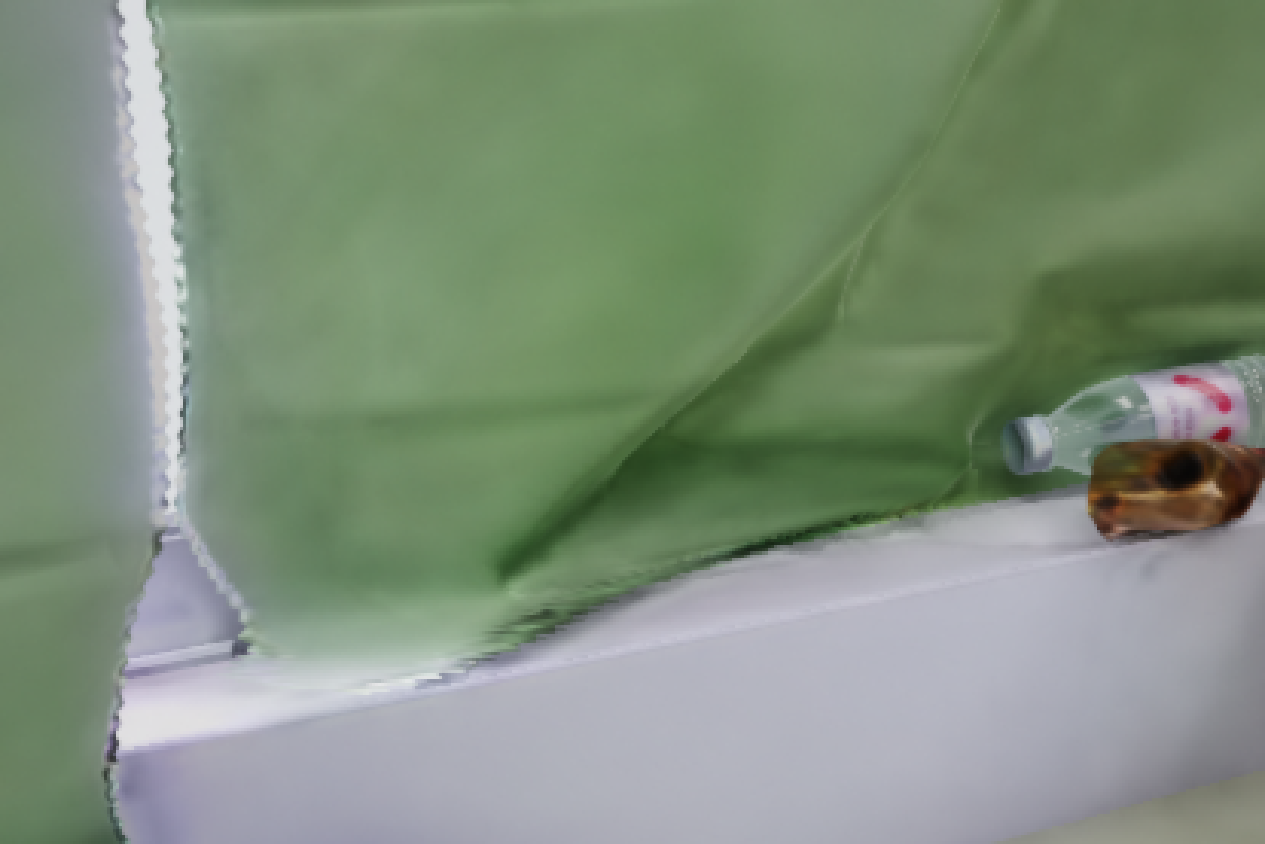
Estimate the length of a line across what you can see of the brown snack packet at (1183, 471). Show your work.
Physical size ≈ 4.8 cm
Edges: (1179, 439), (1192, 529)
Size in pixels = √((1192 − 1179)² + (529 − 439)²) = 91 px
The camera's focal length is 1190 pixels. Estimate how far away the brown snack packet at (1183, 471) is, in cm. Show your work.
Depth = focal length × physical size ÷ size in pixels = 1190 × 4.8 ÷ 91 = 62.8 cm
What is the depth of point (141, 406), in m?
0.430
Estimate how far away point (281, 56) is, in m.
0.481
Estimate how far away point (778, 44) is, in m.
0.512
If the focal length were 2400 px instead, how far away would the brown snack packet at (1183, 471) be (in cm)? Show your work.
Depth = focal length × physical size ÷ size in pixels = 2400 × 4.8 ÷ 91 = 126.6 cm
